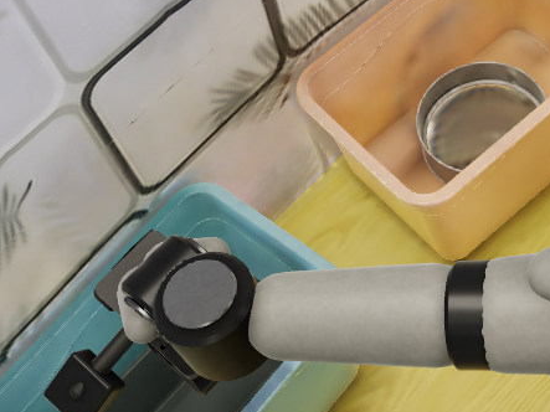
Query: Report the point-to-point distance between pixel 345,375 and pixel 325,376. Give it in millimetres.
Result: Around 43 millimeters.
Query: Camera distance of pixel 422,401? Give it in millimetres.
Result: About 1148 millimeters.
Query: Where along the depth axis is pixel 345,375, counting from the camera? Give it in millimetres.
Result: Estimated at 1150 millimeters.
